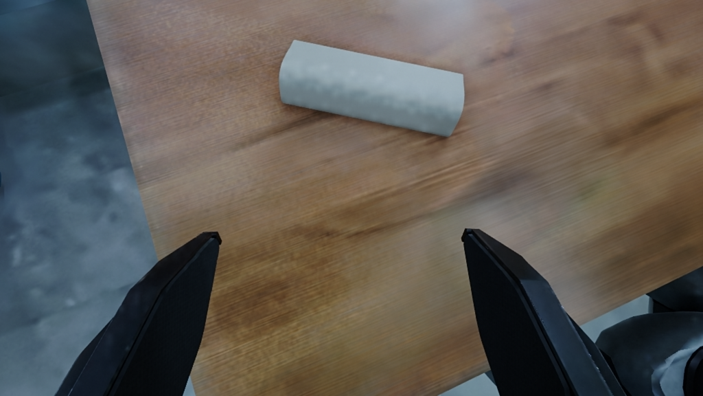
Pixel <167, 328> is how far from the camera? 0.071 meters
how far away is pixel <508, 331> from the camera in this shot 0.073 meters
How far off is the pale grey oblong block @ <333, 93> from whoever took this picture? 0.265 meters
Pixel <117, 342> or pixel <344, 84>: which one is farther away from the camera? pixel <344, 84>
